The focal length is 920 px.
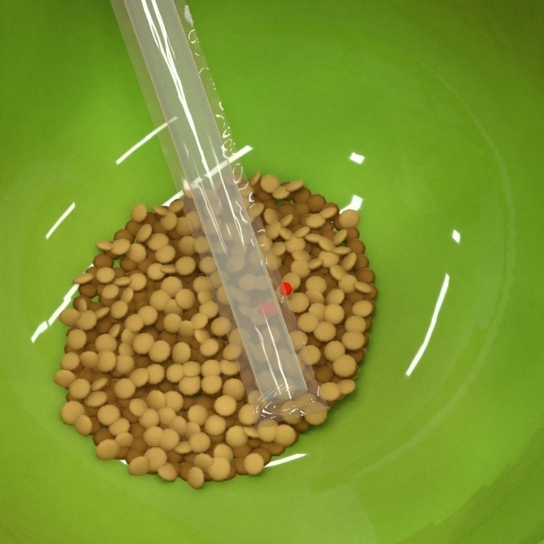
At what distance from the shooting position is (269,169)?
275 mm

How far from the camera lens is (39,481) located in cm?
22.0

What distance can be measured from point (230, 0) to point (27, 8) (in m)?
0.057

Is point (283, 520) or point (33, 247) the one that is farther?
point (33, 247)

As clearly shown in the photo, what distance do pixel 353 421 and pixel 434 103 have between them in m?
0.092

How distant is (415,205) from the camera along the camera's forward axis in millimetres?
262

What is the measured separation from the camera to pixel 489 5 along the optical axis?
0.233m

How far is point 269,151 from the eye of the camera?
275 mm

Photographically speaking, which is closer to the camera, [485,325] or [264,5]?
[485,325]

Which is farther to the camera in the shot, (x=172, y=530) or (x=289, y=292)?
(x=289, y=292)

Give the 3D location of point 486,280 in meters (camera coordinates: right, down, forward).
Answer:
(0.057, 0.002, 0.245)

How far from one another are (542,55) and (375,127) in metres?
0.055

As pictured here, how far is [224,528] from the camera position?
22.2cm

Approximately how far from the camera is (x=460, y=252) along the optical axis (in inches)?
9.93

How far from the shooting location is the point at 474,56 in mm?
245

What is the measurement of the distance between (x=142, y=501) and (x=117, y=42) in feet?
0.416

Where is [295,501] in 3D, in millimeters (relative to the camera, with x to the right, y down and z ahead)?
(6, 57, 228)
